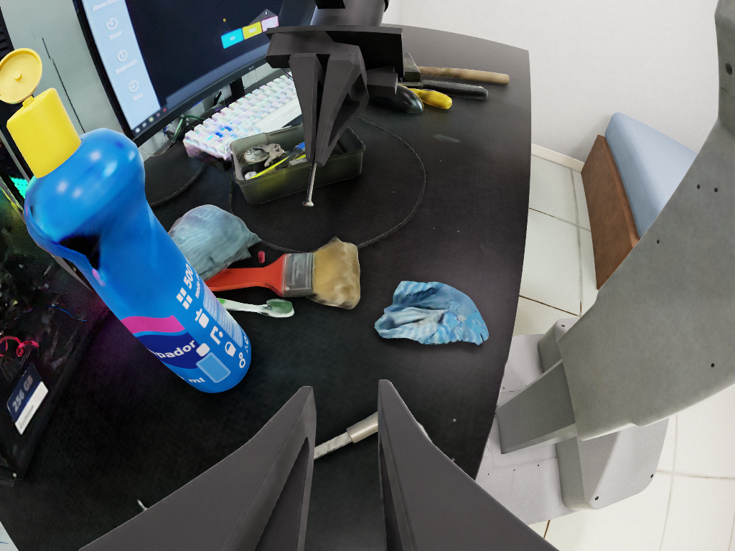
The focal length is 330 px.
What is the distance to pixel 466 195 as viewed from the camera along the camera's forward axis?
1.272 feet

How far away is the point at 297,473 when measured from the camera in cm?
7.5

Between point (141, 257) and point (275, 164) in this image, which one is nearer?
point (141, 257)

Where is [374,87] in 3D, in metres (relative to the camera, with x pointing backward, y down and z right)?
(-0.236, -0.151, 0.005)

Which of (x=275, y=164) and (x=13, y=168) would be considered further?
(x=275, y=164)

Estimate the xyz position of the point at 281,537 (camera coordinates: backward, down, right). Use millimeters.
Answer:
(-62, 65, -21)

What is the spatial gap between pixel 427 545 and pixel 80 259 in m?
0.162

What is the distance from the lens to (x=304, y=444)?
81 millimetres

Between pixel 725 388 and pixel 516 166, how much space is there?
0.388m

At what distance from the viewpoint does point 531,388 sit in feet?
1.803

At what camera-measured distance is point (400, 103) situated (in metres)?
0.506

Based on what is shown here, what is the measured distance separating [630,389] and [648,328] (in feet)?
0.242

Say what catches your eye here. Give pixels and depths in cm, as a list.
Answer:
- paint brush (324,268): 30.3 cm
- silver door handle (369,422): 22.1 cm
- hammer (499,78): 61.1 cm
- blue cleaner bottle (187,328): 17.9 cm
- blue cloth (425,323): 27.2 cm

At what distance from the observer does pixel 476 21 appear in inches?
51.84

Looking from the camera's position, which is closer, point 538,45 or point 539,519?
point 539,519

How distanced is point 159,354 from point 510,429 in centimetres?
68.6

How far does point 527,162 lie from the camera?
43.9 centimetres

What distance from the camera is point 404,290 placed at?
0.297m
